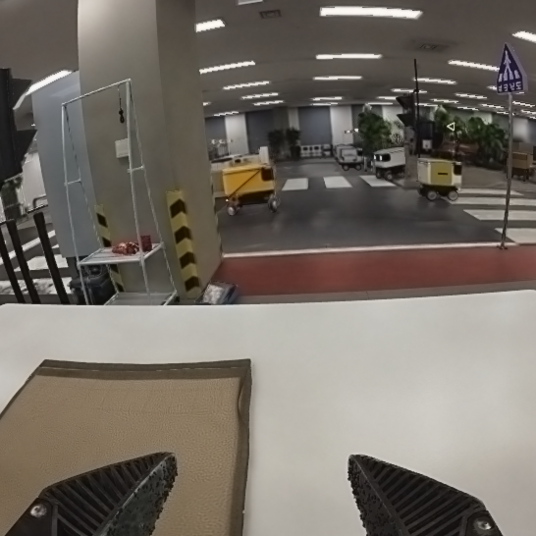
Q: How far left/right must the TCP travel to sit in line with the spot at pixel (347,397)? No need to be exact.
A: 7 centimetres right.
Q: If I'm looking through this camera, how far away is the spot at pixel (347,397)? No need to be exact.
A: Approx. 31 centimetres.
